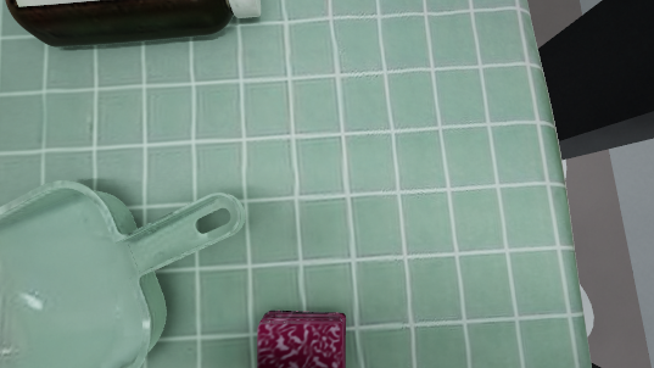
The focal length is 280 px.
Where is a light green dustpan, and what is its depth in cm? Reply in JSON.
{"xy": [32, 269], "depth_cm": 20.4}
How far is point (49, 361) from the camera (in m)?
0.198
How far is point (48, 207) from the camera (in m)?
0.205
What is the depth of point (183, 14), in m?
0.195
